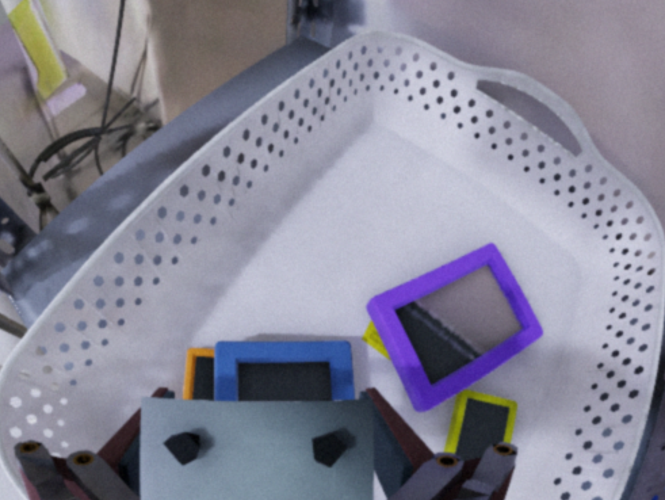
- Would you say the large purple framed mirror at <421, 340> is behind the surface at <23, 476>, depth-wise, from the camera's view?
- yep
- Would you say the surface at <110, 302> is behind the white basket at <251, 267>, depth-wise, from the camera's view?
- nope
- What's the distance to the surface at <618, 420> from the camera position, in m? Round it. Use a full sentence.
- In this image, the depth of the surface at <618, 420> is roughly 0.15 m.
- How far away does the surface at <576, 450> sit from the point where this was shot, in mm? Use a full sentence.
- In camera coordinates, the surface at <576, 450> has a depth of 165 mm.
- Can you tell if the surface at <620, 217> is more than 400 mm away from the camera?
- nope
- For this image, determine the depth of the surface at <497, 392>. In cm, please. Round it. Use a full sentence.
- The z-distance from the camera to the surface at <497, 392> is 21 cm.
